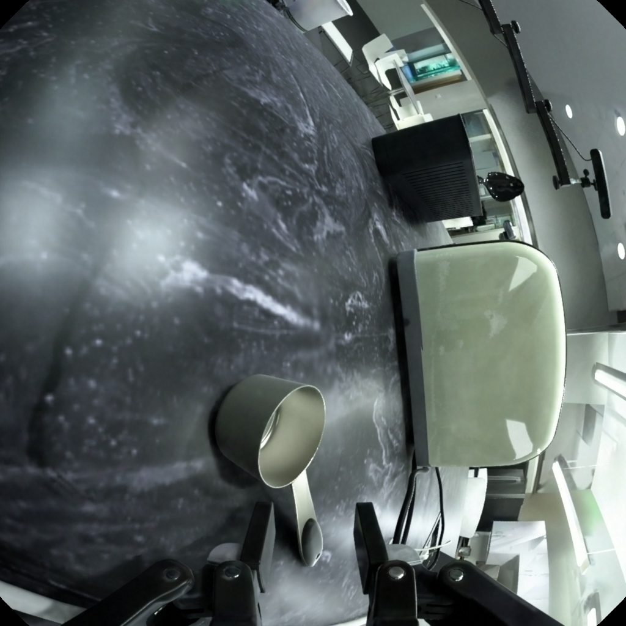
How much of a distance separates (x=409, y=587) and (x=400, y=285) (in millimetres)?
256

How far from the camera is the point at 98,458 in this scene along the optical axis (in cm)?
6.6

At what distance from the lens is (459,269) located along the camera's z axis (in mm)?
248

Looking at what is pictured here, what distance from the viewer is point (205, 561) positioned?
0.284 feet

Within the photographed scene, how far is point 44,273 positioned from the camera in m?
0.059

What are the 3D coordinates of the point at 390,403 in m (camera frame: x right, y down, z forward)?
(0.075, 0.087, 0.263)

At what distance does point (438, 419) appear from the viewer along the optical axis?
270 millimetres

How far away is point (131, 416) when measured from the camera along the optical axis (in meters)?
0.079

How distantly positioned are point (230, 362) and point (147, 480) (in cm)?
5.9

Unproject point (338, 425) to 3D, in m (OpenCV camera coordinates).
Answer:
(0.017, 0.075, 0.183)

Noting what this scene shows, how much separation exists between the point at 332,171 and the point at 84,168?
0.182 m

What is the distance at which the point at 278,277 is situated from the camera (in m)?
0.148

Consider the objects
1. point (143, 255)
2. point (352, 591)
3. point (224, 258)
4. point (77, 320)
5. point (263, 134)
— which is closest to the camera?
point (77, 320)

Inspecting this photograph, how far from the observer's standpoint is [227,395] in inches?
4.04

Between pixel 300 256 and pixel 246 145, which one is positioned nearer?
pixel 246 145

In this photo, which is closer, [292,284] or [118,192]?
[118,192]

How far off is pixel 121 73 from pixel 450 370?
0.322 m
